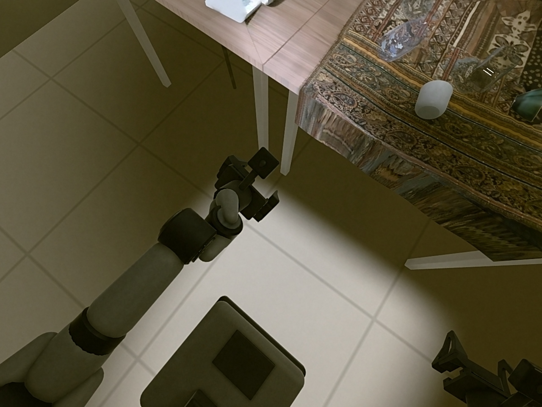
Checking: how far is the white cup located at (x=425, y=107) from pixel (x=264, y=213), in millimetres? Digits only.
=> 473
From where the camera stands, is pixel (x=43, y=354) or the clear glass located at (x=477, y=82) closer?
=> pixel (x=43, y=354)
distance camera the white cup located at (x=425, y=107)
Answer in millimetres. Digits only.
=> 587
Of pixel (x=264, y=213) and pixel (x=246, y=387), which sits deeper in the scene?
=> pixel (x=246, y=387)
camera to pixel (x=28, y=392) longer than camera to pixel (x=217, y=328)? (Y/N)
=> N
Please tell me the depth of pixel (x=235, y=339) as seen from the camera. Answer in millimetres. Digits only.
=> 958
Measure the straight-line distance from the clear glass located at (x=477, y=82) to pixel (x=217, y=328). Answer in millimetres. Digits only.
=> 1165
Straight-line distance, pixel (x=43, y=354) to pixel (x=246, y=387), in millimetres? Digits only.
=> 829
